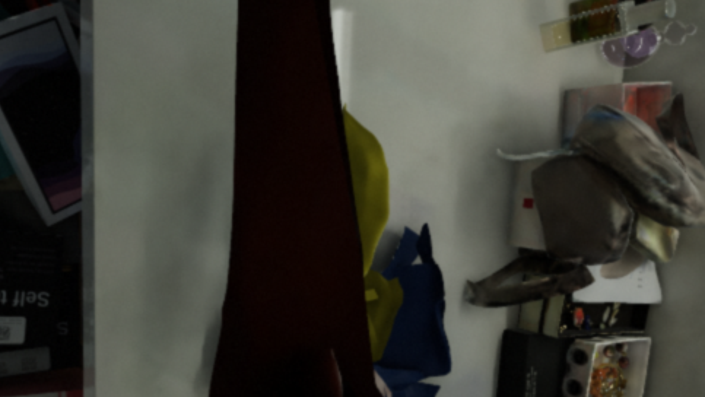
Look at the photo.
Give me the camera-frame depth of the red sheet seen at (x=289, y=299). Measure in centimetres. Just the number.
13.9
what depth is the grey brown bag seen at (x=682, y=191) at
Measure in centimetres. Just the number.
55.1
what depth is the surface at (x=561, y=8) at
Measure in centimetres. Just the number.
71.5
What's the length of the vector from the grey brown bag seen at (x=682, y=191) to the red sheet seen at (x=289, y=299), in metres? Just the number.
0.499
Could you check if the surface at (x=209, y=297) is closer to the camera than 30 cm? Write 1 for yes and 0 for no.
0
